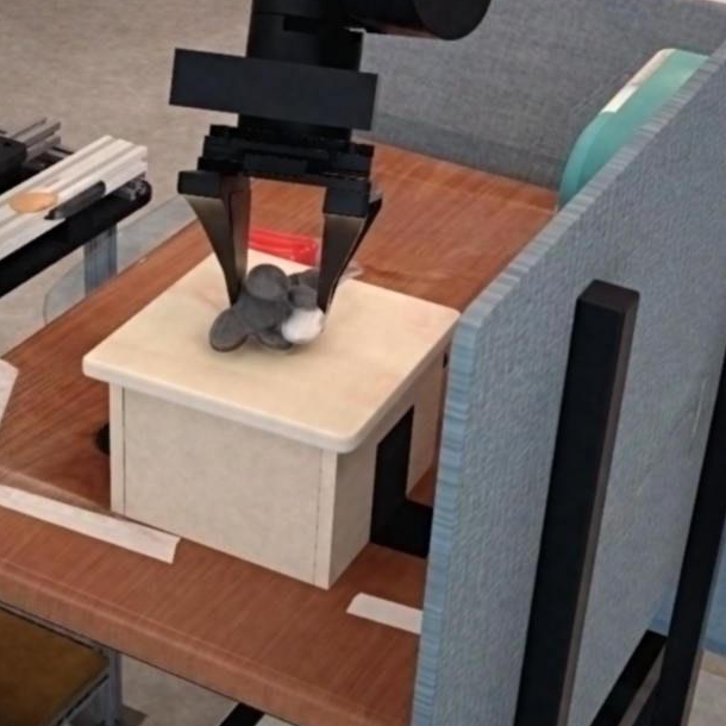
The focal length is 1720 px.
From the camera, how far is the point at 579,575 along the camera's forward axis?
0.75m

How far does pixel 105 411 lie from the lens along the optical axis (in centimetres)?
102.8

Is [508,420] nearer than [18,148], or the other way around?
[508,420]

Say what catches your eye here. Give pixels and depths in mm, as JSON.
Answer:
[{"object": "grey plush mouse", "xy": [282, 324], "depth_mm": 891}]

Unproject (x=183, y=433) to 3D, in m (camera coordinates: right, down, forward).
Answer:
(-0.093, 0.037, 0.893)

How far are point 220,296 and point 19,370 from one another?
179 millimetres

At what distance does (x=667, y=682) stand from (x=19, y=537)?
473 mm

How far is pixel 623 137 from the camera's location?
3.445 feet

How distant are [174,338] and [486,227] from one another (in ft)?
1.37

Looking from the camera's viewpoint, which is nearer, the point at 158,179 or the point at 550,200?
the point at 550,200

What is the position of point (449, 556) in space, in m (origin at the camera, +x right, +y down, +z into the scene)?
(0.032, 0.072, 0.639)

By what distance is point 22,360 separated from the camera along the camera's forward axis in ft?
3.51

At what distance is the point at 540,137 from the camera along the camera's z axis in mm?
1365

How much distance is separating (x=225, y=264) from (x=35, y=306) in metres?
1.62

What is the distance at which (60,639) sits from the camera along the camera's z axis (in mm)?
1600

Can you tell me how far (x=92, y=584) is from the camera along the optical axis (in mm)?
890

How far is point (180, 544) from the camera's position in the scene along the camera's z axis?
92.3cm

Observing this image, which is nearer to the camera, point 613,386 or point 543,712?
point 613,386
